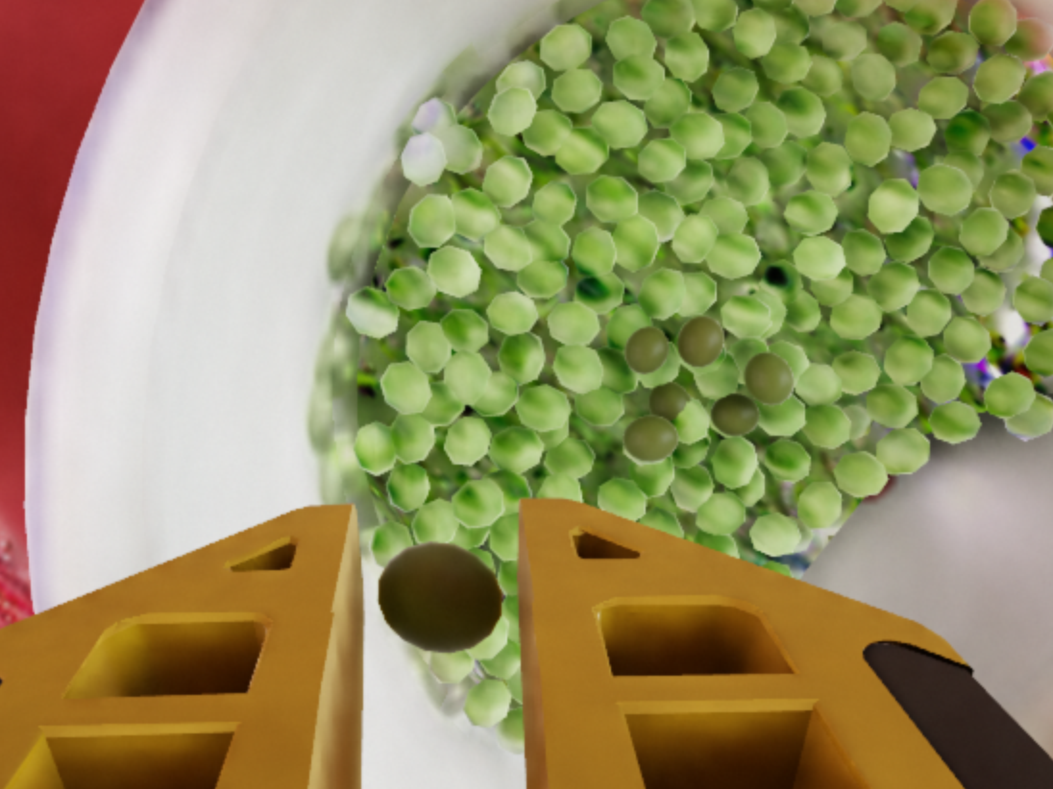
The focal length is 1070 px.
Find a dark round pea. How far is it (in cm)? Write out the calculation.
Location: (450, 607)
Edges: (378, 591), (501, 603)
Apparent size = √((501 − 378)² + (603 − 591)²) = 124 px
Actual size ≈ 1.1 cm
Depth = focal length × actual size / apparent size = 1070 × 1.1 / 124 = 9.5 cm
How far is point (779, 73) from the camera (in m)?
0.23
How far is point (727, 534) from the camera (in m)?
0.23
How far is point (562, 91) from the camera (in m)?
0.23
